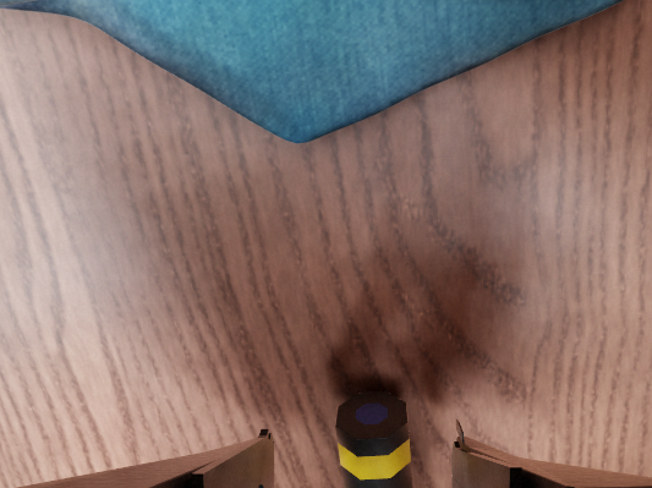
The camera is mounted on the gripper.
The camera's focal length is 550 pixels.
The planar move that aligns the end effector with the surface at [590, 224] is 0.060 meters to the right and 0.062 meters up.
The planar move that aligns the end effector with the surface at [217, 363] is 0.043 meters to the left and 0.020 meters up.
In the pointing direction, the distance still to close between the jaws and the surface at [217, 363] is 0.020 meters.
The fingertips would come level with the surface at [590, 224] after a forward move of 0.007 meters.
